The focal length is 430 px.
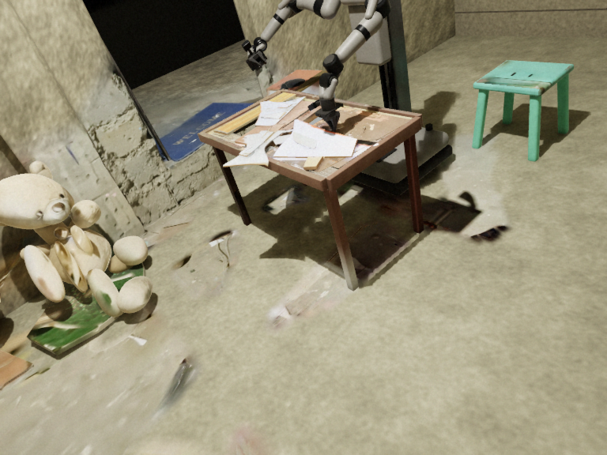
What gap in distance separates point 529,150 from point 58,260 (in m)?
2.434

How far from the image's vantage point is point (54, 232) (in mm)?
2040

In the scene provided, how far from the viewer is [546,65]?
221.5 cm

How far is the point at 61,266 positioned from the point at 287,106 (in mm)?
1370

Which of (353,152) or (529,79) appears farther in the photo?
(529,79)

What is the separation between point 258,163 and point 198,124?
1.698m

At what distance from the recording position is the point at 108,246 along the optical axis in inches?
88.88

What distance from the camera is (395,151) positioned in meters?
2.288

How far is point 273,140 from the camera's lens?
1817 mm

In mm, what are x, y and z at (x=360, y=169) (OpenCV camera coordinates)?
(205, -211, 1546)

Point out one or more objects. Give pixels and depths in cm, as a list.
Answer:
- beige teddy bear (63, 250): 204.3 cm
- waisted white scrap (262, 156): 170.8 cm
- green stool (525, 80): 214.3 cm

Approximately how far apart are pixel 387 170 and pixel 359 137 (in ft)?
1.780

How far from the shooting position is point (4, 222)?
192.8cm

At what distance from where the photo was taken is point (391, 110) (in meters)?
1.775

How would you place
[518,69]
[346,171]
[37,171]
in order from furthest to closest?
[518,69] > [37,171] > [346,171]

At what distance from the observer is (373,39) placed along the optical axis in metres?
1.970

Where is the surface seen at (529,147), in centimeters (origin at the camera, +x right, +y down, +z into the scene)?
(118.3, -41.9, 222.2)

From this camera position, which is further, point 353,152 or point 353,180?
point 353,180
